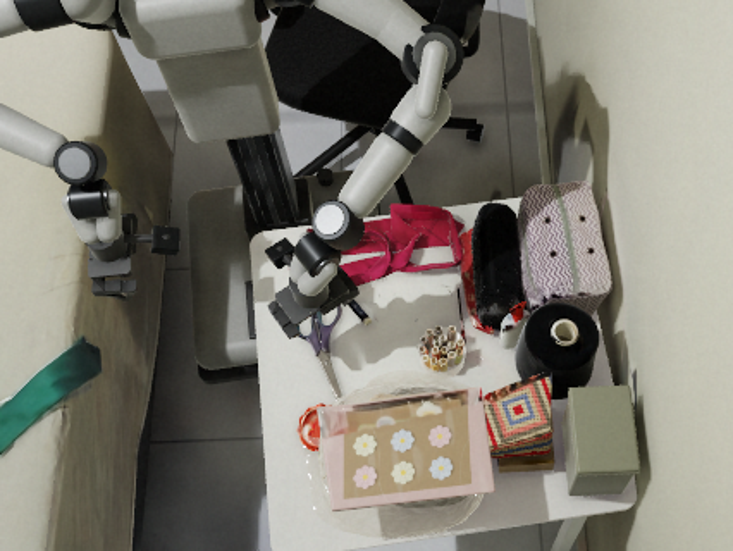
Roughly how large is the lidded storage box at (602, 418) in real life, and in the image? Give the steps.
Physical size: about 13.8 cm
Opposite edges: (599, 385), (608, 475)
Size in pixels = sqrt((608 - 599)^2 + (475 - 385)^2) = 90 px
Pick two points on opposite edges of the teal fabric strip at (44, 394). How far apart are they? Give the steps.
Physical size: about 6.5 cm
Opposite edges: (31, 377), (53, 406)
Size in pixels = sqrt((53 - 31)^2 + (406 - 377)^2) = 36 px
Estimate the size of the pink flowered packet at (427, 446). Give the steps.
Physical size: about 25.3 cm
Opposite edges: (325, 460), (488, 439)
Size in pixels = sqrt((488 - 325)^2 + (460 - 439)^2) = 164 px
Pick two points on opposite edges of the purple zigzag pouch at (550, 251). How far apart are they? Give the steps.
Physical size: about 14.0 cm
Opposite edges: (521, 254), (603, 247)
Size in pixels = sqrt((603 - 521)^2 + (254 - 247)^2) = 82 px
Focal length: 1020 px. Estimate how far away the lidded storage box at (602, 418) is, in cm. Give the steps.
Depth = focal length * physical size / size in pixels = 1020 * 13.8 / 90 = 156.4 cm
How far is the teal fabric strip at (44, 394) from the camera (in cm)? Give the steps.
Depth = focal length * physical size / size in pixels = 1020 * 6.5 / 36 = 184.2 cm
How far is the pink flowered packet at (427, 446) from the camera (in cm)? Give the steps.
Depth = focal length * physical size / size in pixels = 1020 * 25.3 / 164 = 157.4 cm
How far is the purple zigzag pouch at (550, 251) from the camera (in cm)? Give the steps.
Depth = focal length * physical size / size in pixels = 1020 * 14.0 / 82 = 174.1 cm
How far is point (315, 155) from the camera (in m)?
2.831
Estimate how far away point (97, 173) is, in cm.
148.6
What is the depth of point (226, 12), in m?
1.526
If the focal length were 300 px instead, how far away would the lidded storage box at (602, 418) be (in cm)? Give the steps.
Depth = focal length * physical size / size in pixels = 300 * 13.8 / 90 = 46.0 cm
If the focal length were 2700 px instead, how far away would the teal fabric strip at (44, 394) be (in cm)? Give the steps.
Depth = focal length * physical size / size in pixels = 2700 * 6.5 / 36 = 487.5 cm
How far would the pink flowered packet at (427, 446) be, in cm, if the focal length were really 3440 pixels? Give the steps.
Depth = focal length * physical size / size in pixels = 3440 * 25.3 / 164 = 530.7 cm
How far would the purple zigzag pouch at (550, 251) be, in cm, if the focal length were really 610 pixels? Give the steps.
Depth = focal length * physical size / size in pixels = 610 * 14.0 / 82 = 104.1 cm
